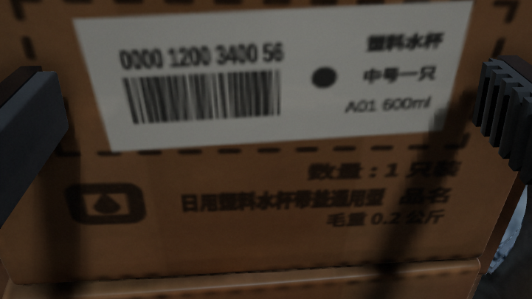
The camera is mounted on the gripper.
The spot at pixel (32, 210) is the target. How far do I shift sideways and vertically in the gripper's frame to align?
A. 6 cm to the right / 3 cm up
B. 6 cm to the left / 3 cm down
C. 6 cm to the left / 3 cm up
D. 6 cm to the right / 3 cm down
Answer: B
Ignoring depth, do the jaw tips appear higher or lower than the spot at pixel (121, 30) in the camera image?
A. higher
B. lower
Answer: B
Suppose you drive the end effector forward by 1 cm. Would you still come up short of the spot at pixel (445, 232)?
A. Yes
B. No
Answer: A
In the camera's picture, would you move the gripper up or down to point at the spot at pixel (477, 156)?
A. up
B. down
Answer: B
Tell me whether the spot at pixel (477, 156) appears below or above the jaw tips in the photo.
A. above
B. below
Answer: B
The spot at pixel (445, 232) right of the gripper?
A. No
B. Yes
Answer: B
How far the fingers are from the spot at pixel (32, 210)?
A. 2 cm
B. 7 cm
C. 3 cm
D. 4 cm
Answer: B
